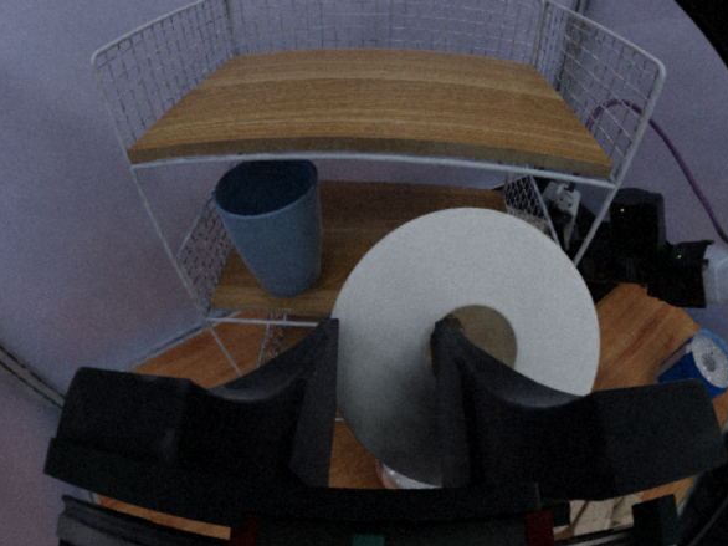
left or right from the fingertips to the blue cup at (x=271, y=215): left
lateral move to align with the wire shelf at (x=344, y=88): left 1.2 inches
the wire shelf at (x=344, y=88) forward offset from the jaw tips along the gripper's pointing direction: 6.2 inches
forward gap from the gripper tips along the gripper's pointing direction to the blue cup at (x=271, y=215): 3.7 inches
